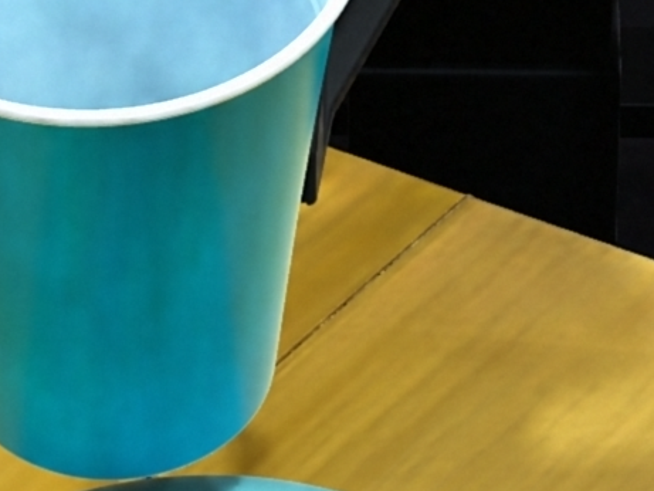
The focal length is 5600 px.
Question: does the teal cup near <80, 214> exceed 8 ft in distance from the camera
a) Yes b) No
Answer: b

Question: Where along the depth axis is point <56, 13>, counting from the camera?
a) 1.7 ft b) 3.5 ft c) 0.8 ft d) 0.4 ft
Answer: b

Question: Distance of point <107, 192> from the lens?
a) 1.7 ft b) 6.4 ft c) 3.3 ft
Answer: c

Question: I'd like the distance from the camera to point <370, 480>.
a) 4.0 ft b) 7.6 ft
Answer: a

Question: Judging from the image, how far is point <80, 487> from the teal cup near <80, 214>?
a) 1.3 ft b) 0.4 ft c) 0.2 ft d) 0.7 ft
Answer: d

